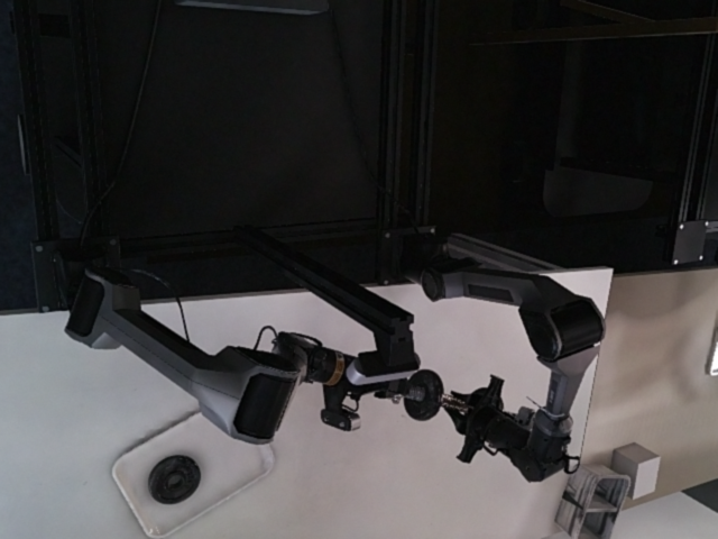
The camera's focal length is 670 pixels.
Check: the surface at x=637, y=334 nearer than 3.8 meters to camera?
yep
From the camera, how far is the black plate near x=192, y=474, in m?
1.21 meters
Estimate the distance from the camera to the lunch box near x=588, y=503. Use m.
1.71 meters
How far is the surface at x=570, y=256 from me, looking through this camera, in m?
2.64 meters
